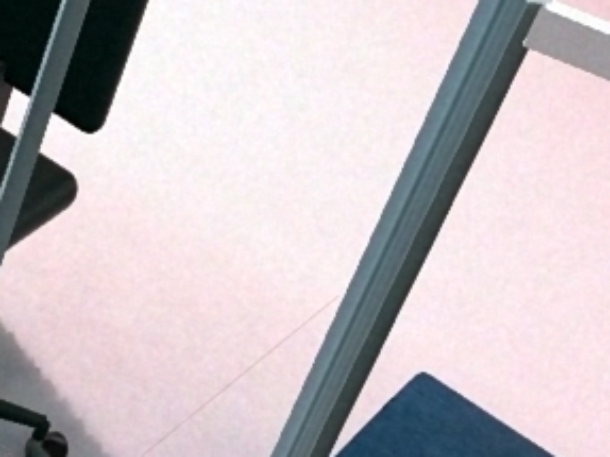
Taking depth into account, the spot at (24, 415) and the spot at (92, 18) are 0.68 metres apart.
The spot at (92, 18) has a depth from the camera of 3.22 metres.
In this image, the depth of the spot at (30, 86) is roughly 3.33 metres.
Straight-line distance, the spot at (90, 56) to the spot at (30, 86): 0.13 metres.
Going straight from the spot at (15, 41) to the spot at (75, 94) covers 0.12 metres.
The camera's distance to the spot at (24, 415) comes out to 3.49 metres.
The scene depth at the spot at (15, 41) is 3.31 metres.
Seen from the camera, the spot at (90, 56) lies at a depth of 3.25 metres.
